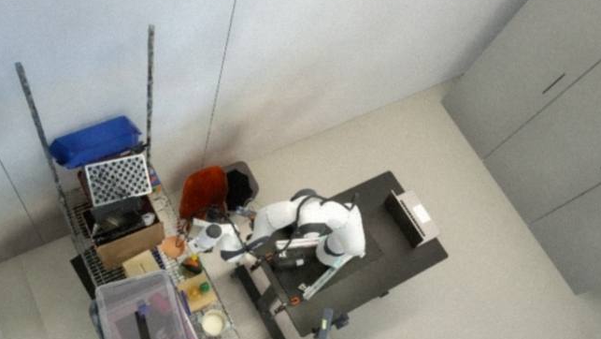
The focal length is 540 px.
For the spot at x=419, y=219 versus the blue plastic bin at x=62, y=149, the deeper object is the spot at x=419, y=219.
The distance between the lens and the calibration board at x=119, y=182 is 8 feet.
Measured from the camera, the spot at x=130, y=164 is 8 feet away.
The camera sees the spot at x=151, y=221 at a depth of 8 feet.
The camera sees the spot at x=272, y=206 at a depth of 8 feet.
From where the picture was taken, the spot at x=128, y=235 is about 8 feet away.
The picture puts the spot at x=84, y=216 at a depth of 8 feet.
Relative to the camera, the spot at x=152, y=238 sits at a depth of 9 feet.
